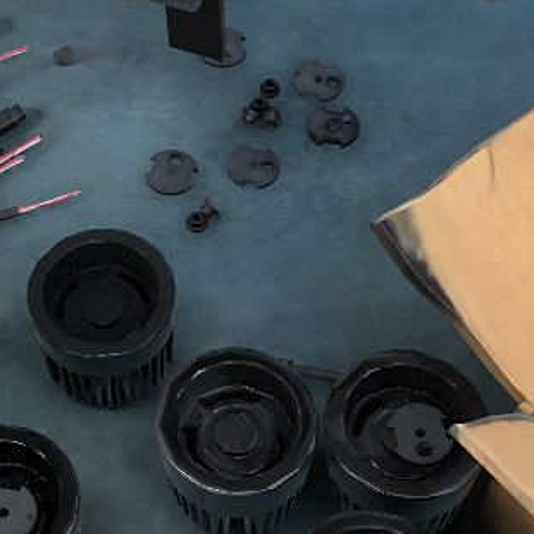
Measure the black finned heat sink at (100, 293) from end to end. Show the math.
Physical size ≈ 7.3 cm
Edges: (100, 229), (100, 404)
Size in the image = 404 - 229 = 175 px
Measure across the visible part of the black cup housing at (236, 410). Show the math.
Physical size ≈ 6.3 cm
Edges: (236, 347), (236, 518)
Size in the image = 518 - 347 = 171 px
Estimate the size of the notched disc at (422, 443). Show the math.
Physical size ≈ 2.4 cm
Edges: (413, 403), (427, 465)
Size in the image = √((427 - 413)² + (465 - 403)²) = 64 px
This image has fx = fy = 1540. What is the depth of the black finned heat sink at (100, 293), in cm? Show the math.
Distance = focal length × physical size / size in the image = 1540 × 7.3 / 175 = 64.2 cm
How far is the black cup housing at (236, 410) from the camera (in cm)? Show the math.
Distance = focal length × physical size / size in the image = 1540 × 6.3 / 171 = 56.7 cm
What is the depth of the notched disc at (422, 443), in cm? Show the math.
Distance = focal length × physical size / size in the image = 1540 × 2.4 / 64 = 57.8 cm
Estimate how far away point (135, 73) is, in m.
0.738
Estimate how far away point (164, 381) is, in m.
0.637
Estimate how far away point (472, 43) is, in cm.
73.5
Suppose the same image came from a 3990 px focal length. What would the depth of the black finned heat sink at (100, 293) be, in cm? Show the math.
Distance = focal length × physical size / size in the image = 3990 × 7.3 / 175 = 166.4 cm
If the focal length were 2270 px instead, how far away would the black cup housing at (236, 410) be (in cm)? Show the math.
Distance = focal length × physical size / size in the image = 2270 × 6.3 / 171 = 83.6 cm
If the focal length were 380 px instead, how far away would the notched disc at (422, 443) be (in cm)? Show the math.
Distance = focal length × physical size / size in the image = 380 × 2.4 / 64 = 14.2 cm
